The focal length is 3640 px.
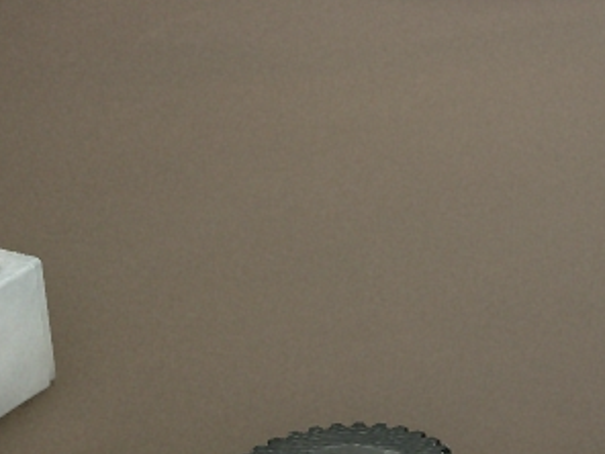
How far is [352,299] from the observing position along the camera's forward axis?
0.583m

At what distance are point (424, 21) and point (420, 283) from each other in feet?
0.432

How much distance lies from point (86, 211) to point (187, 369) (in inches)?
2.91

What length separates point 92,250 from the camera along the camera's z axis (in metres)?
0.613

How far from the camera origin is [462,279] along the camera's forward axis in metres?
0.587

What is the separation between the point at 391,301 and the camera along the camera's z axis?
58.1 centimetres

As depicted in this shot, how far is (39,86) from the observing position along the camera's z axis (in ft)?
2.276

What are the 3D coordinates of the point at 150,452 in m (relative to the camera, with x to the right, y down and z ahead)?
(-0.022, 0.033, 0.536)

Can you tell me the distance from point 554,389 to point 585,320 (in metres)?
0.026

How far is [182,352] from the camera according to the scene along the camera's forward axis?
0.569 meters

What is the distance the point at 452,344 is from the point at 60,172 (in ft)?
0.369

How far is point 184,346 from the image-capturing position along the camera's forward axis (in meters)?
0.572

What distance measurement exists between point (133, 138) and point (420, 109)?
0.052 metres

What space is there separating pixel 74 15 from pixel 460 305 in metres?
0.180

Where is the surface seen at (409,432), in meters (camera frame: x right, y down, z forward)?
(0.015, 0.029, 0.509)

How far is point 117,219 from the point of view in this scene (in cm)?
62.5

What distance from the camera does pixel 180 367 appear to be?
22.22 inches

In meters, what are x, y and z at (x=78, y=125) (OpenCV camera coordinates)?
(-0.041, -0.019, 0.671)
